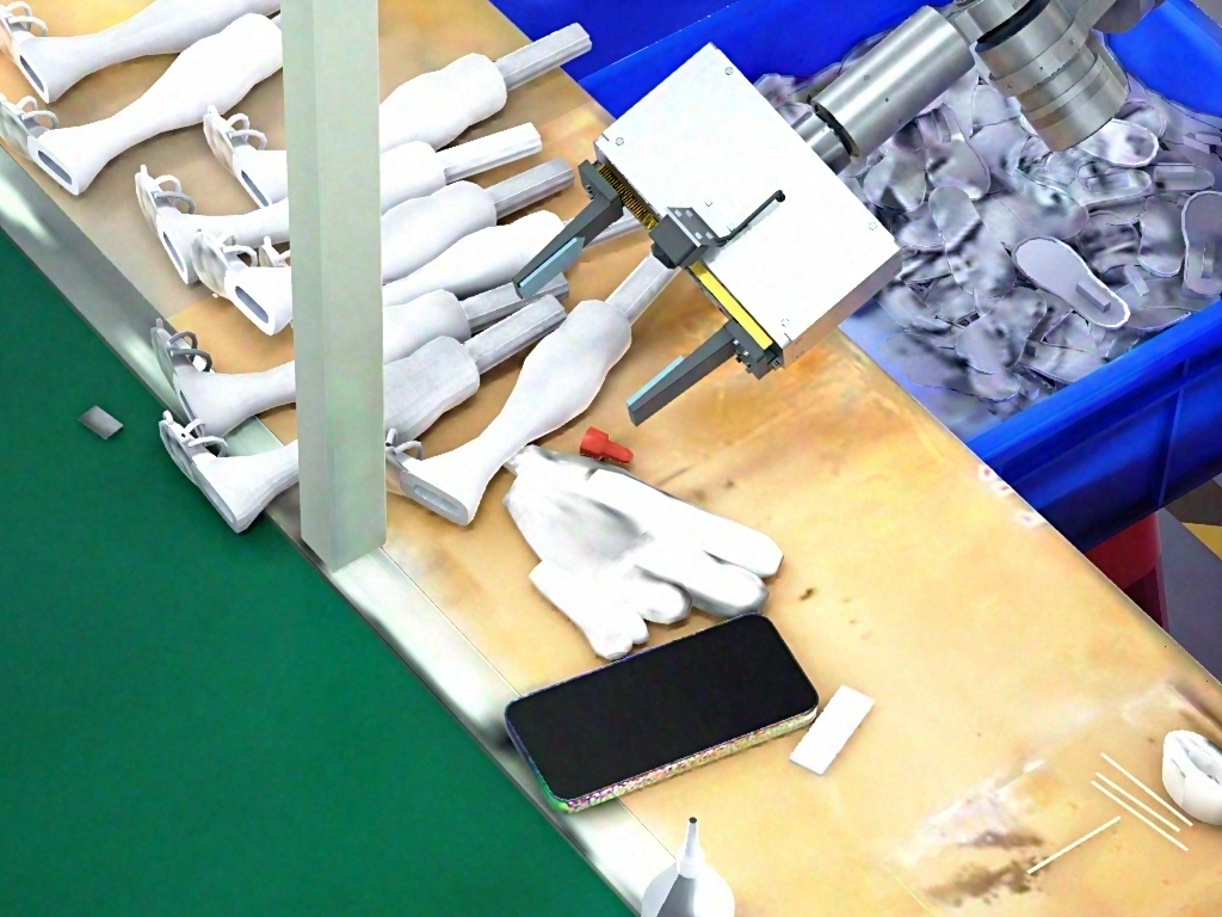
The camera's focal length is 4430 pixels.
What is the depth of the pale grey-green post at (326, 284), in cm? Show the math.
Physical size ~ 4.6 cm
Edge pixels: (291, 285), (381, 283)
Size in pixels = sqrt((381 - 291)**2 + (285 - 283)**2) = 90 px
Distance = focal length * physical size / size in pixels = 4430 * 4.6 / 90 = 226.4 cm
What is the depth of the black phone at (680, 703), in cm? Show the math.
Physical size ~ 15.9 cm
Edge pixels: (525, 762), (796, 660)
Size in pixels = sqrt((796 - 525)**2 + (762 - 660)**2) = 290 px
Distance = focal length * physical size / size in pixels = 4430 * 15.9 / 290 = 242.9 cm
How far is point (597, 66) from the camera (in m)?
3.18
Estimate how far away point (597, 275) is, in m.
2.55
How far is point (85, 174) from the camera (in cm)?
256.5
